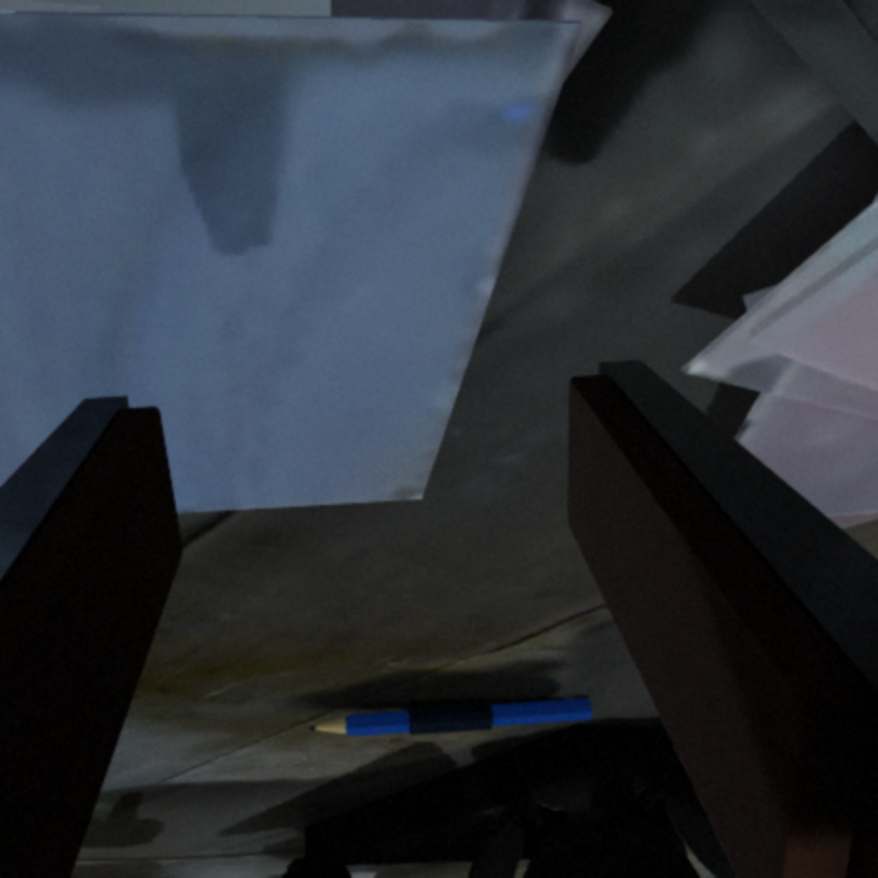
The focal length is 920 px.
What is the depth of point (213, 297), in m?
0.13
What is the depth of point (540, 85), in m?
0.10
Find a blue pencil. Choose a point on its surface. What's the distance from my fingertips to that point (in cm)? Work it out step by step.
Where the fingertips would meet: at (370, 465), depth ≈ 8.5 cm
Blue pencil: at (406, 717), depth ≈ 39.6 cm
Ahead = object depth − fingertip depth = 39.6 − 8.5 = 31.1 cm
Right of the fingertips ≈ 0.5 cm
Down from the fingertips ≈ 11.8 cm
Total distance = √(ahead² + right² + down²) = √(31.1² + 0.5² + 11.8²) = 33.3 cm
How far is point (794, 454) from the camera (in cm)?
18.6
